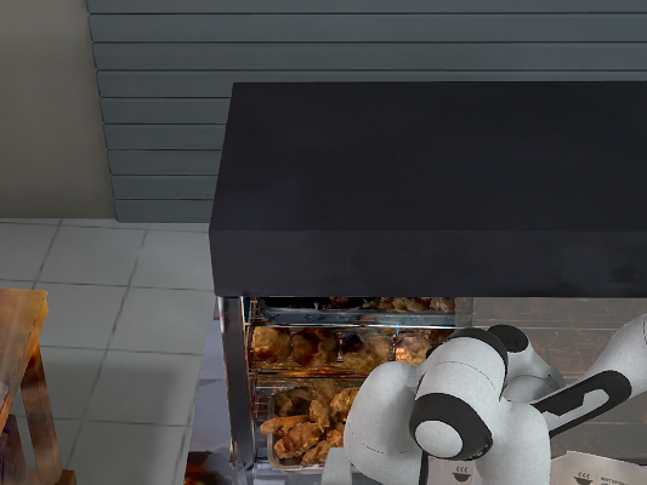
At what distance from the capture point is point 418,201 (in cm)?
243.0

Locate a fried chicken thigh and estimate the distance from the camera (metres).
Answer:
[308,352], 2.619 metres

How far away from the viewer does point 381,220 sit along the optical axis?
7.851 feet

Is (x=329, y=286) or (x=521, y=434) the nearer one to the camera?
(x=521, y=434)

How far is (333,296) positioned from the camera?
8.061ft

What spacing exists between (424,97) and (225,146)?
0.39 metres

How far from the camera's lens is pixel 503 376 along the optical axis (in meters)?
2.09

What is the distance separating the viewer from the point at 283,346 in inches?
104.29

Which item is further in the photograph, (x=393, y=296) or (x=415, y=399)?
(x=393, y=296)

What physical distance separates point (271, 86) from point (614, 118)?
2.074 feet

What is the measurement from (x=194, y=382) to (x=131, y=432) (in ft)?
0.86

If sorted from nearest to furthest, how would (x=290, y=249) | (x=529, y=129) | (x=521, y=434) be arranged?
(x=521, y=434) < (x=290, y=249) < (x=529, y=129)

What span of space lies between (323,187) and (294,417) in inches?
17.54

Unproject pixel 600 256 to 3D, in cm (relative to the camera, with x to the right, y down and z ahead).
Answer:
(45.1, 2.3, 238.3)

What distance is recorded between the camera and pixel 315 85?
2.73 m

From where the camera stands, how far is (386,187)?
246.5cm

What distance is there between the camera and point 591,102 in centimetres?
265.7

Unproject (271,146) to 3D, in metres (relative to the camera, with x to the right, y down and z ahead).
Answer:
(-0.092, -0.170, 2.573)

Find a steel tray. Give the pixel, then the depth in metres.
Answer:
(370, 318), 2.549 metres
